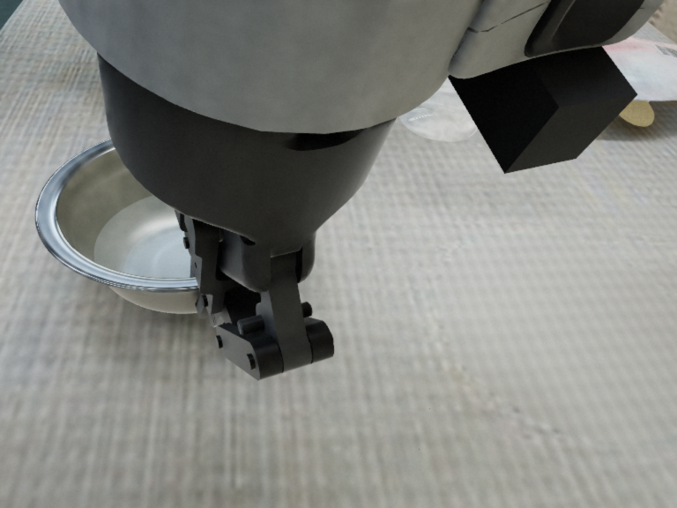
Estimate the camera's range to the spot at pixel (438, 384). Round it. Don't use digits.
=> twenty-nine centimetres
Estimate the camera's range to the spot at pixel (532, 474). Round it. Don't use digits.
=> twenty-six centimetres
Estimate the camera's range to the spot at pixel (434, 91). Round it. Don't use digits.
=> twelve centimetres
Estimate the camera's range to the spot at pixel (360, 331). Round it. Don't use digits.
=> thirty-one centimetres
